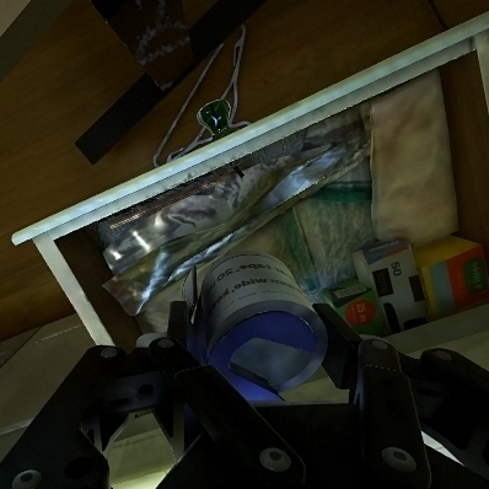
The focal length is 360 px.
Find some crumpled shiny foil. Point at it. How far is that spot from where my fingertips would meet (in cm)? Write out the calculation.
Where the fingertips would meet: pixel (246, 317), depth ≈ 17.3 cm
Crumpled shiny foil: pixel (149, 272), depth ≈ 39.9 cm
Forward = object depth - fingertip depth = 39.9 - 17.3 = 22.6 cm
Right of the fingertips ≈ -7.4 cm
Down from the fingertips ≈ -2.9 cm
Distance = √(forward² + right² + down²) = √(22.6² + (-7.4)² + (-2.9)²) = 24.0 cm
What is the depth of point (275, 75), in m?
0.977
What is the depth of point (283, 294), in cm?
14.0
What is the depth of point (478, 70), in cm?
28.5
